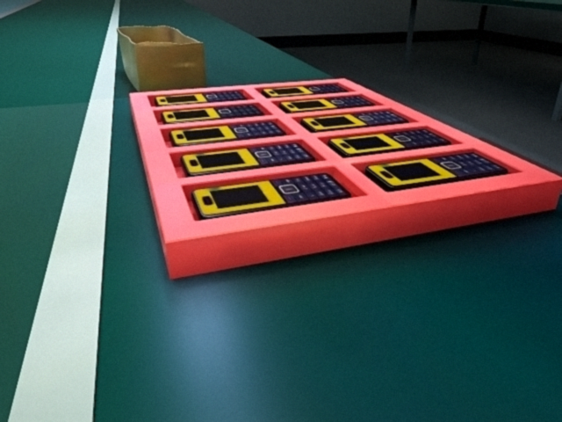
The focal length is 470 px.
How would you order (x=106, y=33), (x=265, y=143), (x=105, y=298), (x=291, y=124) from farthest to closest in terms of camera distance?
(x=106, y=33)
(x=291, y=124)
(x=265, y=143)
(x=105, y=298)

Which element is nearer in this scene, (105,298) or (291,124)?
(105,298)

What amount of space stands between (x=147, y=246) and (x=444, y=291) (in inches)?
8.02

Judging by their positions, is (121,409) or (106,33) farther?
(106,33)

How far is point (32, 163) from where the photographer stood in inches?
19.26

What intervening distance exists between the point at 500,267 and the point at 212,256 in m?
0.192

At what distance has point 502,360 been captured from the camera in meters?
0.242

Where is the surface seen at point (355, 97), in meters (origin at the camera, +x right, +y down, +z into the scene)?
(0.097, -0.148, 0.617)

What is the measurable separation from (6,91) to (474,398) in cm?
81.1

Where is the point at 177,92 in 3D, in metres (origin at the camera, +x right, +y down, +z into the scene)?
(-0.138, -0.157, 0.631)

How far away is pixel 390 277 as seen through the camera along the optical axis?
307 mm

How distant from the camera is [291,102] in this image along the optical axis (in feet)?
1.941

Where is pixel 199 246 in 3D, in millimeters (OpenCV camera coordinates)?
(-51, 22, 298)

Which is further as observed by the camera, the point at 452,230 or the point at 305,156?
the point at 305,156

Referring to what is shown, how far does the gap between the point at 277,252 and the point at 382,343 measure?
0.097 m

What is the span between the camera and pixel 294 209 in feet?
1.077

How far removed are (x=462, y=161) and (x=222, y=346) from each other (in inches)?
10.89

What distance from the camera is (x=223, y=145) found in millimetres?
446

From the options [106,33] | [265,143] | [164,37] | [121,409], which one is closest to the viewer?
[121,409]

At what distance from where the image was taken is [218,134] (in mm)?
475

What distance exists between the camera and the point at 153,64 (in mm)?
729

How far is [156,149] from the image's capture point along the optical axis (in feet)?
1.423

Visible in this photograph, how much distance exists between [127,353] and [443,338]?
0.551 feet
